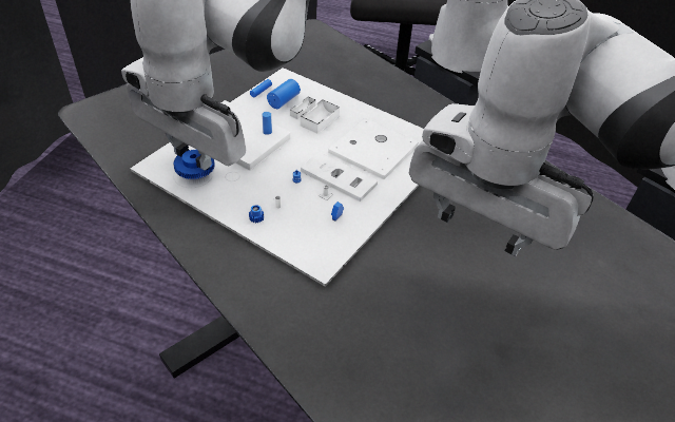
please estimate depth for the large blue battery cylinder @ (282, 92)
Measure in millimeters. Just the number.
1043
What is the Euclidean distance between the surface at (391, 226) and the large blue battery cylinder @ (282, 92) (millimeters)? Just the number.
341
How much more depth does the large blue disc gear @ (192, 170) have than the surface at (522, 181) (millimeters)? Just the number.
279
